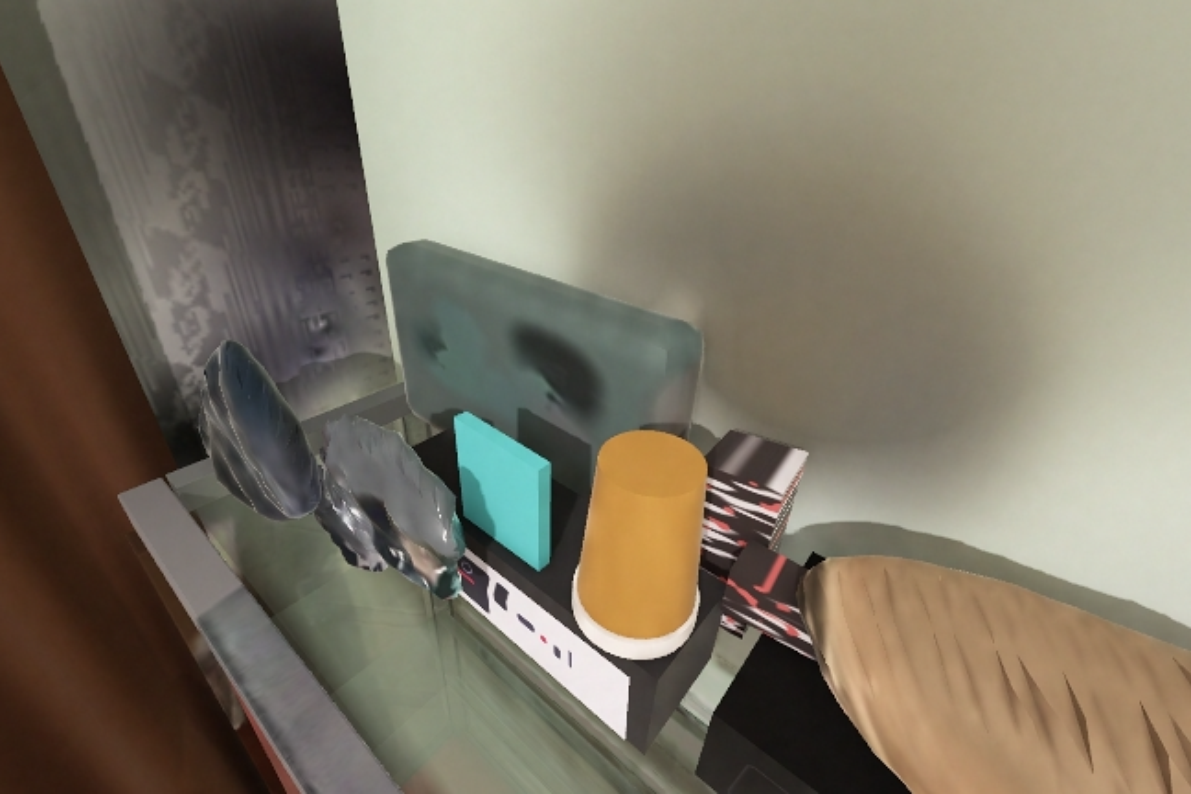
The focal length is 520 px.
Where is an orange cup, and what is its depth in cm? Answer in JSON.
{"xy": [635, 500], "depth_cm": 32.4}
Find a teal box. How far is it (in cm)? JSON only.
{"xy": [500, 467], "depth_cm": 42.3}
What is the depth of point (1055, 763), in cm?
25.8
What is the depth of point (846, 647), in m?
0.337
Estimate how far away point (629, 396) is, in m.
0.497
